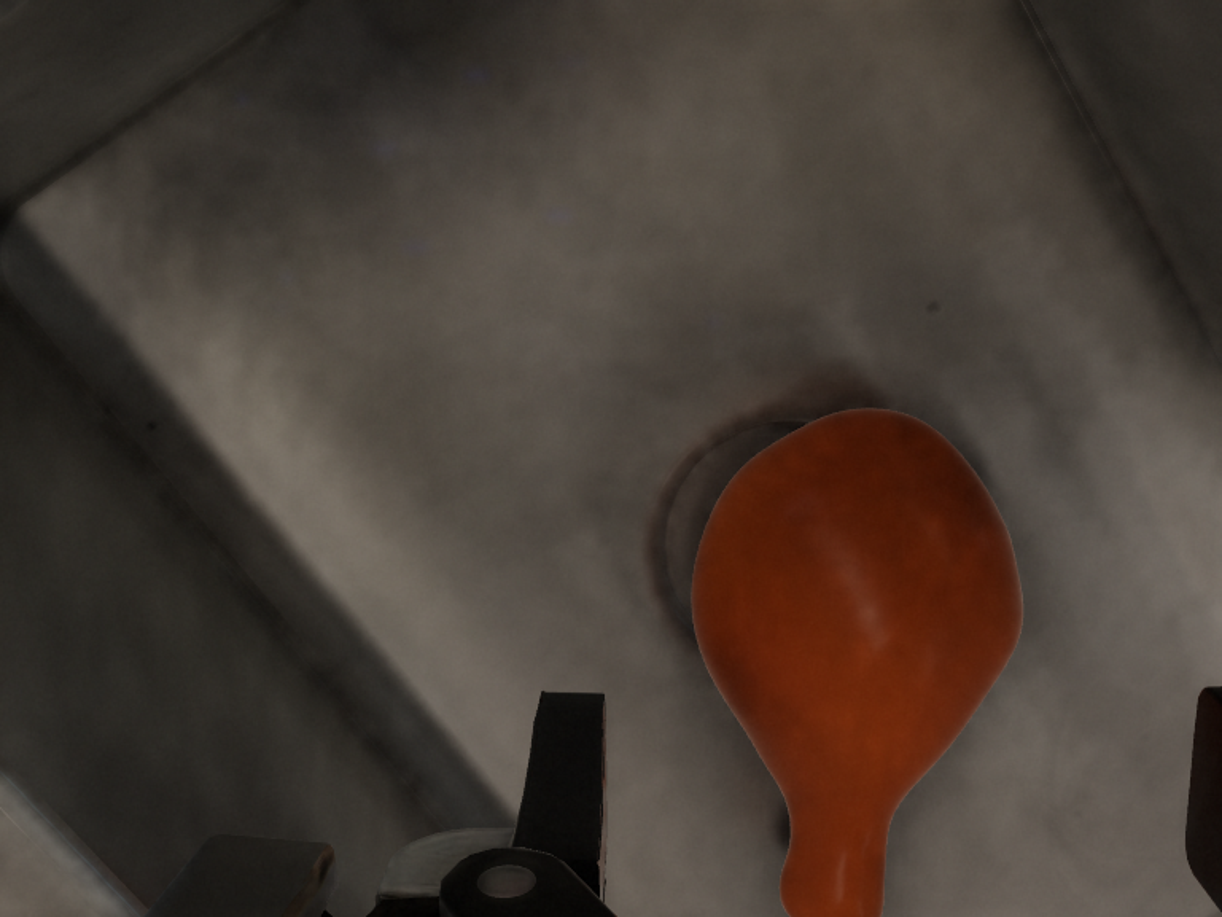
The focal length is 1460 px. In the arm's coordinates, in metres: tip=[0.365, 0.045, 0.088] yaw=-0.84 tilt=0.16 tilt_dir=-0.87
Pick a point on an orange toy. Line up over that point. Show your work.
Orange toy: pixel (844, 612)
Where the gripper would land: (807, 624)
Error right in the picture ≈ 0.004 m
Error up in the picture ≈ 0.003 m
Picture right, in the arm's axes = (cos(yaw), sin(yaw)) = (cos(-0.84), sin(-0.84)) = (0.667, -0.745)
Picture up, in the arm's axes = (-sin(yaw), cos(yaw)) = (0.745, 0.667)
Move = error right * picture right + error up * picture up = 0.004 * (0.667, -0.745) + 0.003 * (0.745, 0.667) = (0.005, -0.001) m
Goal = tip + move = (0.365, 0.045) + (0.005, -0.001) = (0.370, 0.044) m
Distance to move = sqrt(0.005^2 + (-0.001)^2) = 0.005 m
Lined up before the move (within 0.02 m)? 0.005 < 0.02, so yes
